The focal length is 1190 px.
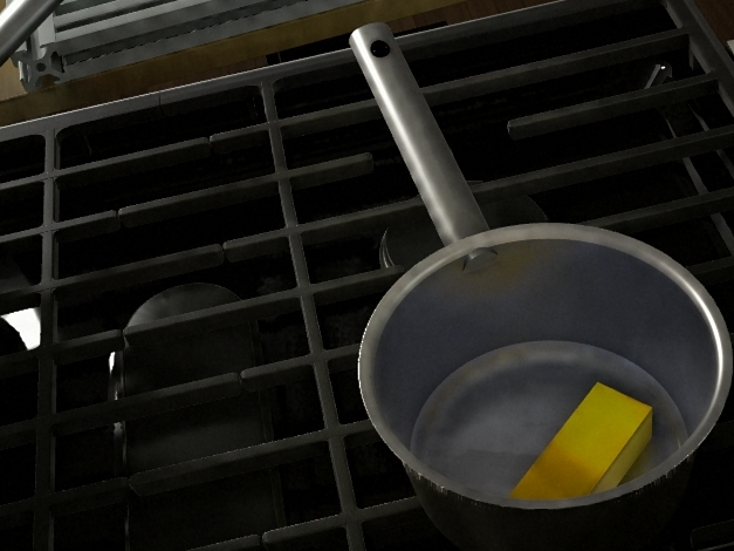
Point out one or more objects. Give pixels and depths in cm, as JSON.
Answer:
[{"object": "stove grate", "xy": [88, 121], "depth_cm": 80.3}, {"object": "small steel pot", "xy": [488, 325], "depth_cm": 58.7}]

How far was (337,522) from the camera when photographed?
0.556 meters

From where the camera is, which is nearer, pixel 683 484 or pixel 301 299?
pixel 683 484

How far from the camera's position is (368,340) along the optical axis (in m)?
0.524

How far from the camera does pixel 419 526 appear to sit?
62.3 cm

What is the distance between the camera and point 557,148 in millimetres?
814

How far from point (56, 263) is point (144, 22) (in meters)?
0.286

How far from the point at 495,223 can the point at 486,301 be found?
0.160m

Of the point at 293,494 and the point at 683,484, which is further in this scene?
the point at 293,494

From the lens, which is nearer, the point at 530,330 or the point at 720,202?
the point at 530,330

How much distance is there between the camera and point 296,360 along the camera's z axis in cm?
62.8

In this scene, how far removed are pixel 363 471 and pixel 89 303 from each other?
0.235 meters

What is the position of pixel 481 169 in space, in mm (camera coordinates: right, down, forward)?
(78, -72, 811)

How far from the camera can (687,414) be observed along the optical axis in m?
0.544

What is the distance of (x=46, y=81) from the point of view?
3.144ft

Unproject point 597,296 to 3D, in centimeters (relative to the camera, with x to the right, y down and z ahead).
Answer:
(11.0, 1.0, 56.9)

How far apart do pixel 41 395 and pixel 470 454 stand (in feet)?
0.772

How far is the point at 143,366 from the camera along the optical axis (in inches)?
27.17
